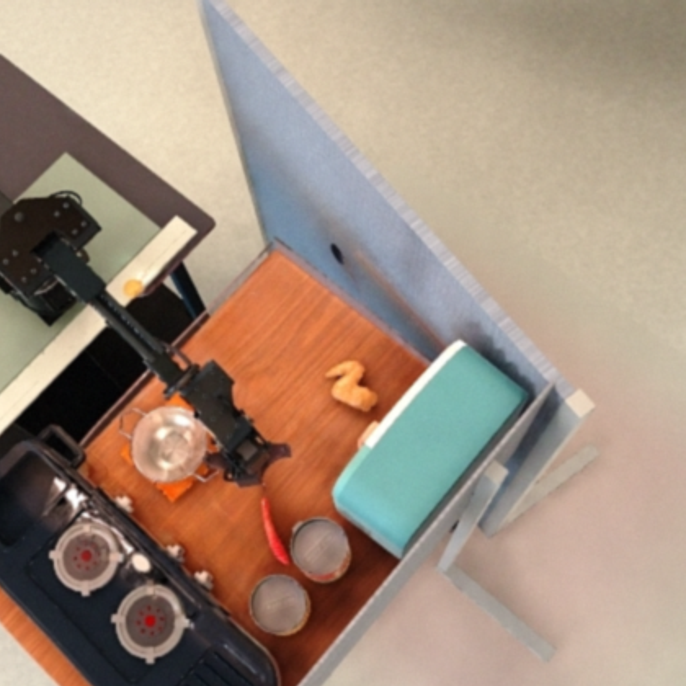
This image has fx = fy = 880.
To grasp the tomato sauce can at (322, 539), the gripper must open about 6.6 cm.
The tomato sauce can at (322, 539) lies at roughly 100.2 cm from the camera.
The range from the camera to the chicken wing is 112.9 cm.
